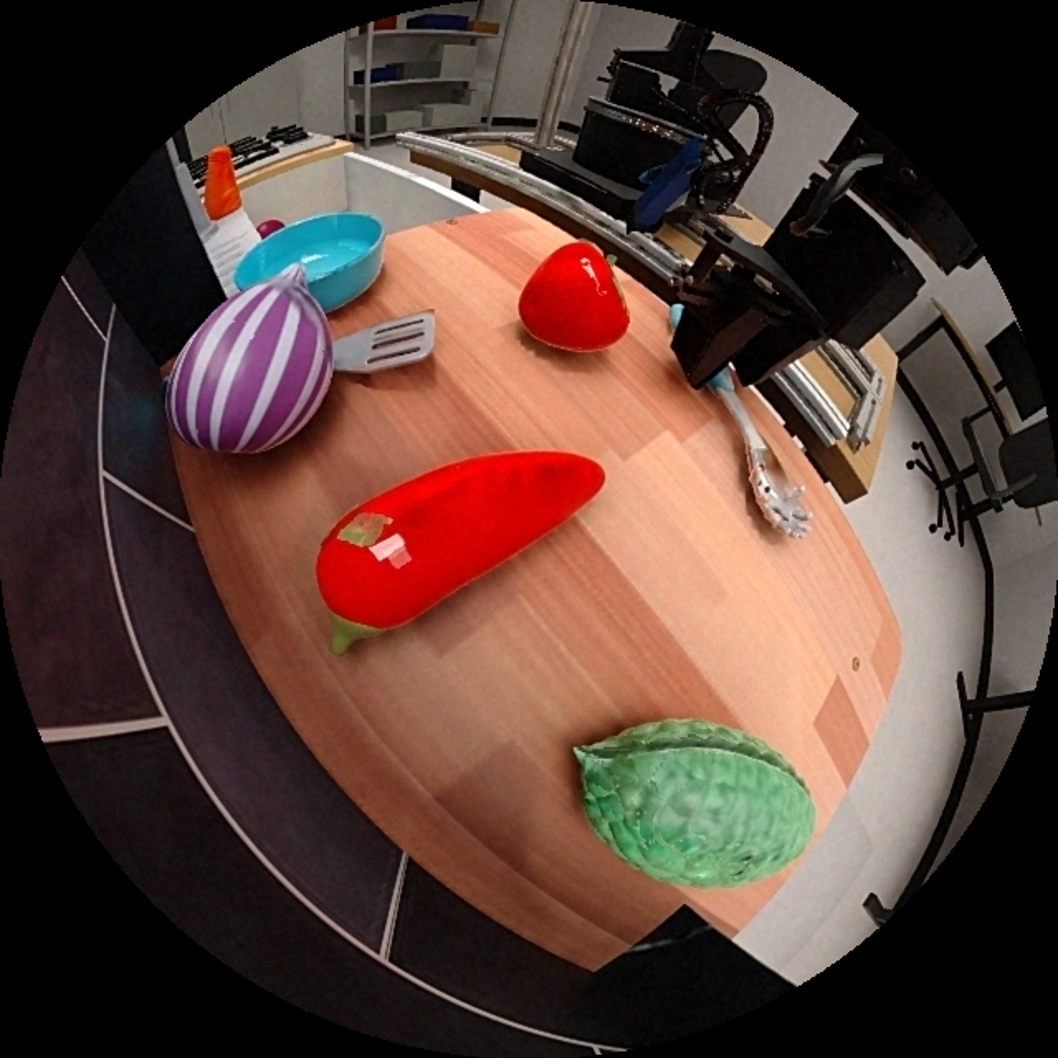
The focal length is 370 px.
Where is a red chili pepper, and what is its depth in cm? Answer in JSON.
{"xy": [448, 546], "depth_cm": 7.7}
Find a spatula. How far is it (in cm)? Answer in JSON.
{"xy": [359, 354], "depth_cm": 11.3}
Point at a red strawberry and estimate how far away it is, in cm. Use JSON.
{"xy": [567, 309], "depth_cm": 11.0}
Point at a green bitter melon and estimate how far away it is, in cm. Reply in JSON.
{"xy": [695, 776], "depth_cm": 5.8}
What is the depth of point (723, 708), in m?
0.104
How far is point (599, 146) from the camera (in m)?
0.181
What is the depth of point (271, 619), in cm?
8.7
